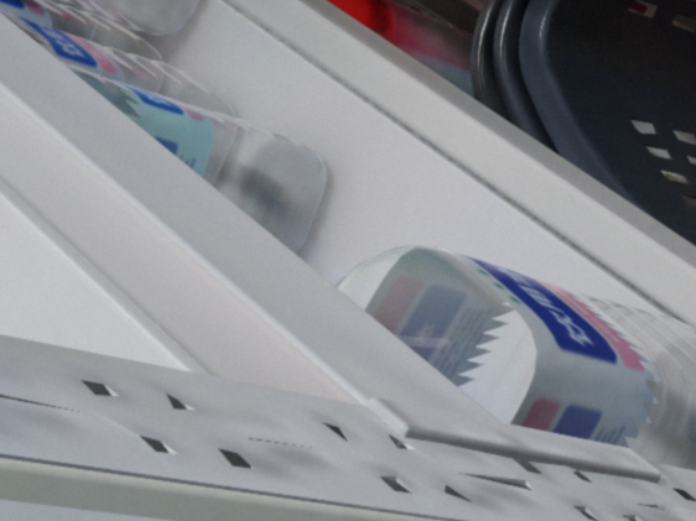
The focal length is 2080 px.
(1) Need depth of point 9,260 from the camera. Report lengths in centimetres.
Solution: 51.7 cm.
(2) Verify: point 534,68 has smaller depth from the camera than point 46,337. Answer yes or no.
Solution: No.
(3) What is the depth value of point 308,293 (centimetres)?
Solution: 48.8 cm.
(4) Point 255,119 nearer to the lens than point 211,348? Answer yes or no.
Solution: No.
